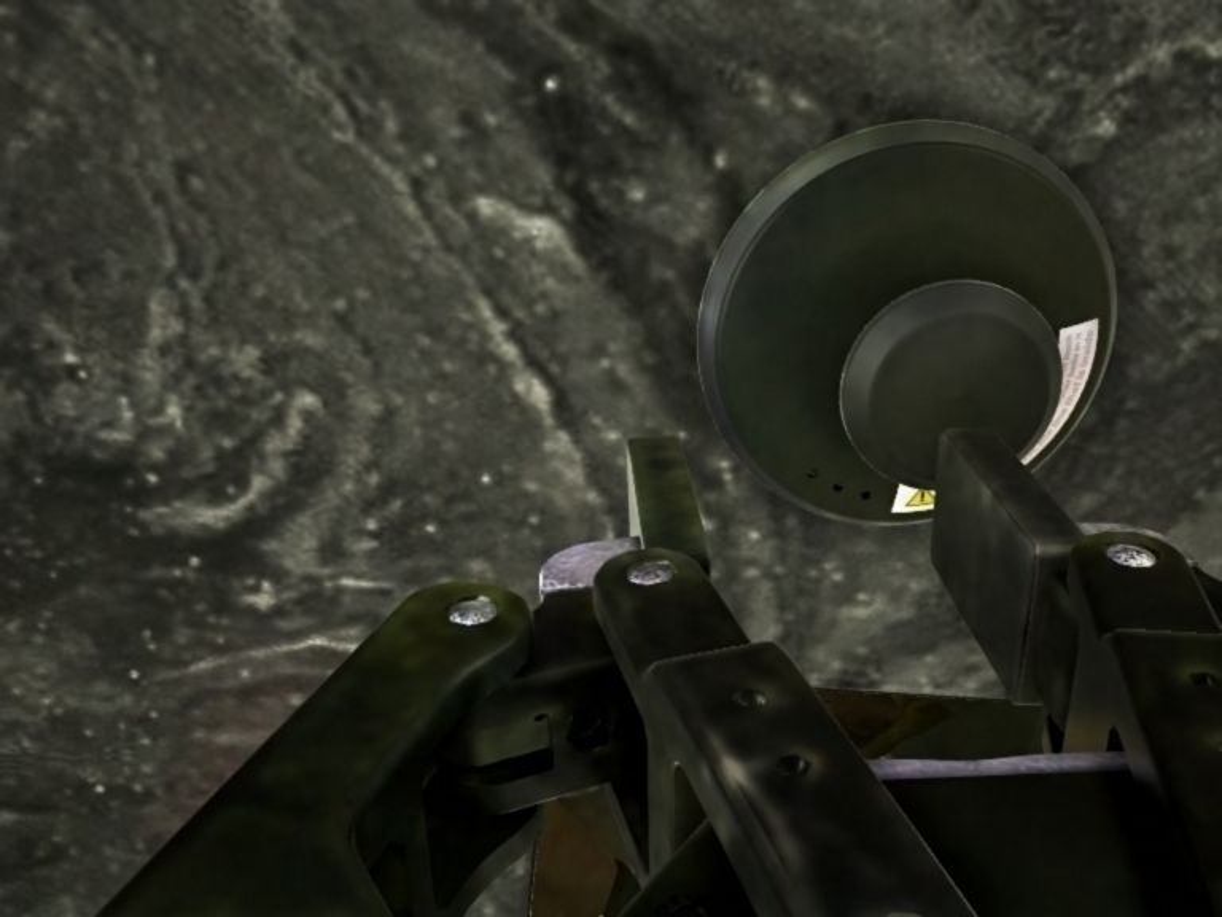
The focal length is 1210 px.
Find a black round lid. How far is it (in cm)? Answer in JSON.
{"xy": [872, 308], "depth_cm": 22.1}
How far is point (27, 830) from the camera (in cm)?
28.9
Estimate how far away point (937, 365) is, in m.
0.201
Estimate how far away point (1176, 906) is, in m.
0.083
